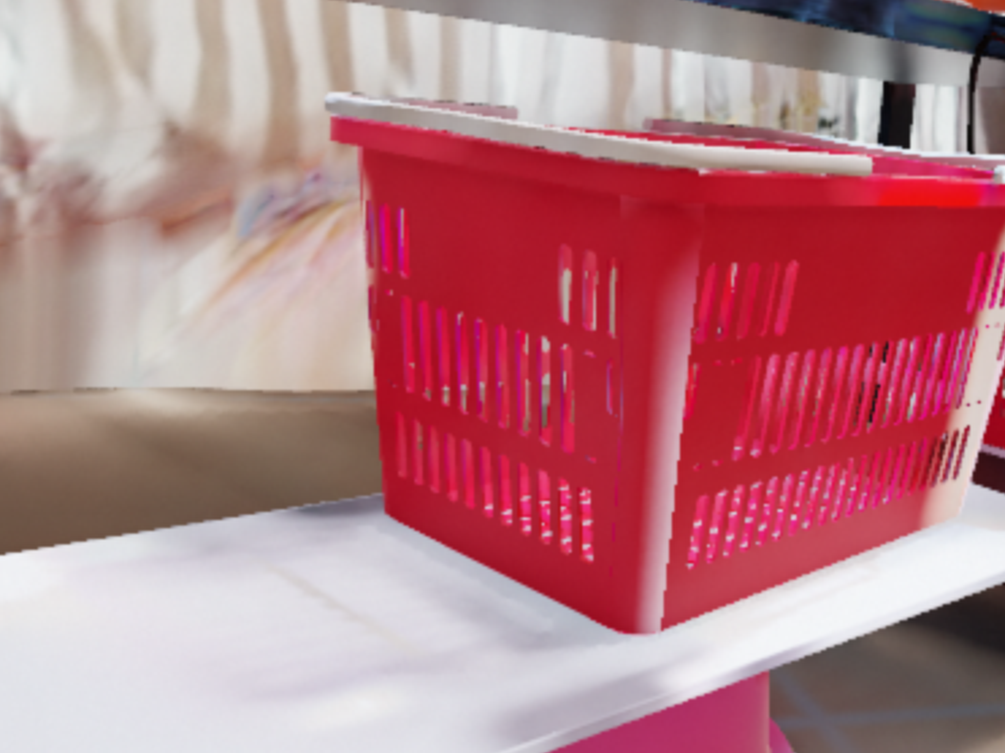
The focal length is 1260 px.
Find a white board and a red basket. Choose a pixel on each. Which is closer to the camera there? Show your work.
White board: at (17, 702), depth ≈ 41.6 cm
Red basket: at (851, 223), depth ≈ 55.7 cm
Comparison: 41.6 < 55.7
Answer: white board
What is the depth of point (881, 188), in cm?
54.8
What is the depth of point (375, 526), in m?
0.615
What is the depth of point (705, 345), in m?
0.501
